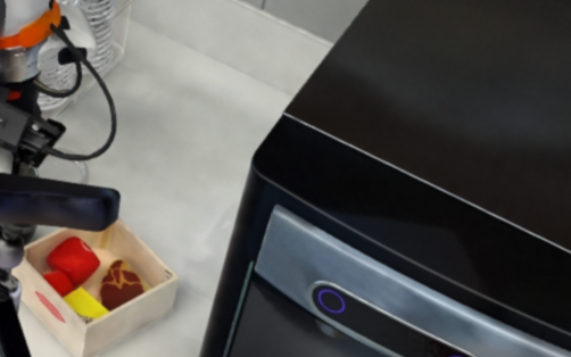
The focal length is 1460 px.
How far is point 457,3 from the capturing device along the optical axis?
1.488 metres

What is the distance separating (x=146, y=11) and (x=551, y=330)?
98.8cm

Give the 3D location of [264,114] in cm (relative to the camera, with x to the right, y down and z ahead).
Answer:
(-2.8, -8.7, 197.9)

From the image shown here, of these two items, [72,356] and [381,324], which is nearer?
[381,324]

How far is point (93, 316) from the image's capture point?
1.640 m

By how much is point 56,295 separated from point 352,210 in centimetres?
47.9

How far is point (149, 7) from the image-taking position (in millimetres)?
2031

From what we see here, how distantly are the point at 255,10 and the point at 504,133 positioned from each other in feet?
2.170

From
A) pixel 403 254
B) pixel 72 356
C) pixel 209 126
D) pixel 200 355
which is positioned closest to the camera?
pixel 403 254

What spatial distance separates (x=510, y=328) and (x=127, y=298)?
1.936 ft

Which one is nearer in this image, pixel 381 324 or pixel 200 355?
pixel 381 324

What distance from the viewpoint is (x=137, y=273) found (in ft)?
5.643

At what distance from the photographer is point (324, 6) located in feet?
6.253

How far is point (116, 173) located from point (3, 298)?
0.604 meters

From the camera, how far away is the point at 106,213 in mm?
1214

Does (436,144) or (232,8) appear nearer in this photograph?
(436,144)

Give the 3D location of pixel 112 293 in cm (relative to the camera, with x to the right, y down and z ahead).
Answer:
(-20.0, 13.3, 169.0)

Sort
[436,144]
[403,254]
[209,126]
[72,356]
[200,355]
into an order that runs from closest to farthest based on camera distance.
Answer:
[403,254], [436,144], [200,355], [72,356], [209,126]

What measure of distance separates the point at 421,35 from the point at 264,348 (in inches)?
13.87

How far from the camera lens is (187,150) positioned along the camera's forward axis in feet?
6.240

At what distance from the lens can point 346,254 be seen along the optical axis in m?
1.258

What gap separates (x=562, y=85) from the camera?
1.430m

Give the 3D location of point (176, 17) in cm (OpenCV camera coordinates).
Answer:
(-14.9, -22.1, 202.1)
